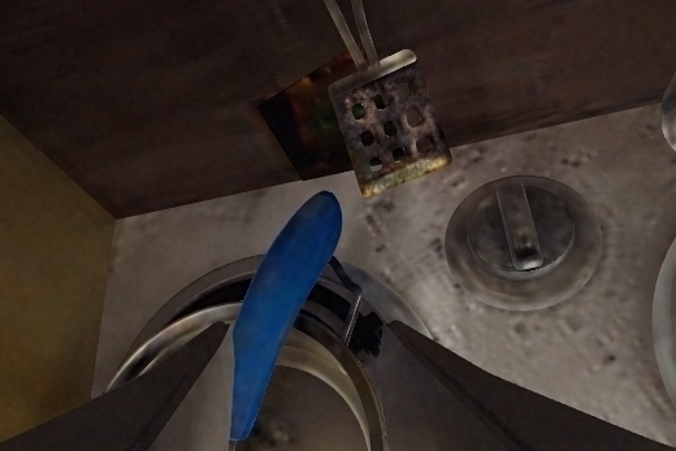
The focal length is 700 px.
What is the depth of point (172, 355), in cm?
8.9
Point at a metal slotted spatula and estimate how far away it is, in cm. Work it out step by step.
Pixel: (384, 69)
Endpoints: (331, 103), (422, 73)
Apparent size = √((422 − 331)² + (103 − 73)²) = 96 px
Real size ≈ 2.6 cm
Distance = focal length × real size / apparent size = 700 × 2.6 / 96 = 19.0 cm
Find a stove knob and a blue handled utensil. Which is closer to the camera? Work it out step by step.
Stove knob: pixel (523, 244), depth ≈ 23.5 cm
Blue handled utensil: pixel (258, 347), depth ≈ 21.0 cm
Depths: 21.0 < 23.5
Closer: blue handled utensil
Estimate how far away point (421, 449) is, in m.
0.088
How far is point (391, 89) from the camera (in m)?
0.192
